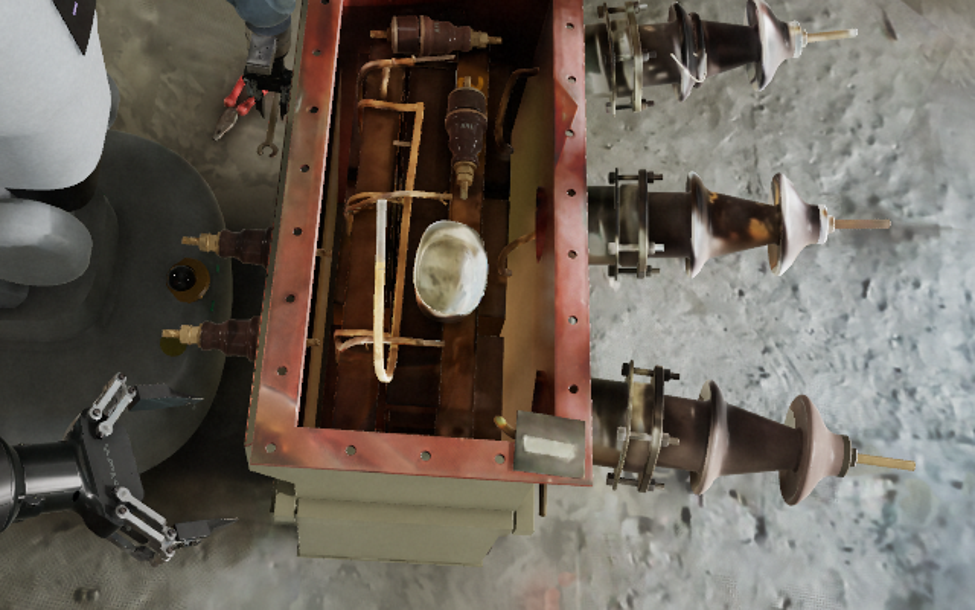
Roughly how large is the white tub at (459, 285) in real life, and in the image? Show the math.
True size ~ 12.4 cm
Edges: (450, 221), (450, 322)
Size in pixels = 322 - 221 = 101 px
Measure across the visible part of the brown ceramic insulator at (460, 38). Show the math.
True size ~ 11.6 cm
Edges: (419, 36), (502, 40)
Size in pixels = sqrt((502 - 419)**2 + (40 - 36)**2) = 83 px
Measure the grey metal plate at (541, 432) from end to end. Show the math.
True size ~ 7.4 cm
Edges: (515, 440), (584, 449)
Size in pixels = sqrt((584 - 515)**2 + (449 - 440)**2) = 70 px
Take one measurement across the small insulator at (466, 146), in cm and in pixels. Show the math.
True size ~ 11.4 cm
Edges: (466, 108), (466, 197)
Size in pixels = 197 - 108 = 89 px
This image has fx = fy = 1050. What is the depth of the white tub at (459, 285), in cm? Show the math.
Depth = focal length * true size / size in pixels = 1050 * 12.4 / 101 = 128.9 cm
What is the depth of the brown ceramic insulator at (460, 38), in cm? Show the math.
Depth = focal length * true size / size in pixels = 1050 * 11.6 / 83 = 146.7 cm
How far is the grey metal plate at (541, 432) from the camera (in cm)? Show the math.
Depth = focal length * true size / size in pixels = 1050 * 7.4 / 70 = 111.0 cm
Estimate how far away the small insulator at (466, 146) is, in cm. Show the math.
Depth = focal length * true size / size in pixels = 1050 * 11.4 / 89 = 134.5 cm
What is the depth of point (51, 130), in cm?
107.5
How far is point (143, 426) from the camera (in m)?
1.49
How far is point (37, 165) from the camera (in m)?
1.13
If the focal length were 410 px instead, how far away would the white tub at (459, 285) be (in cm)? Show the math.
Depth = focal length * true size / size in pixels = 410 * 12.4 / 101 = 50.3 cm
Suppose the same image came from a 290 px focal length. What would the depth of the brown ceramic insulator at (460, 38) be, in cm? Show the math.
Depth = focal length * true size / size in pixels = 290 * 11.6 / 83 = 40.5 cm
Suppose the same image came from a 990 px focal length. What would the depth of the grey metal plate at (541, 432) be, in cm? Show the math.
Depth = focal length * true size / size in pixels = 990 * 7.4 / 70 = 104.7 cm
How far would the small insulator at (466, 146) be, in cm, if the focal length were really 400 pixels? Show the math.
Depth = focal length * true size / size in pixels = 400 * 11.4 / 89 = 51.2 cm
